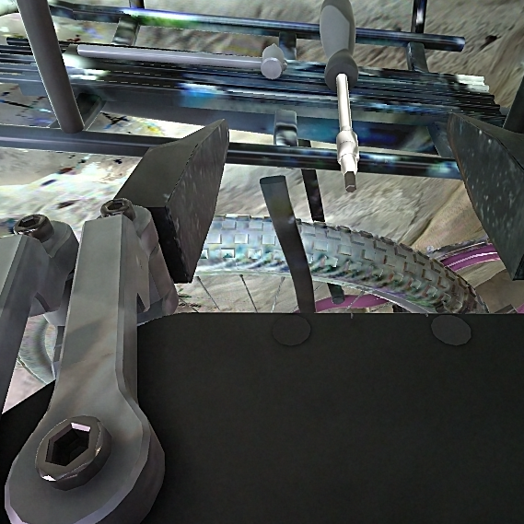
[INFO] the surface at (x=481, y=243) sideways distance from gripper: 17.2 cm right.
[INFO] the surface at (x=332, y=7) or the bicycle at (x=304, y=91) closer to end-of-arm tool: The bicycle at (x=304, y=91).
[INFO] jaw tip to the surface at (x=332, y=26) distance: 13.1 cm.
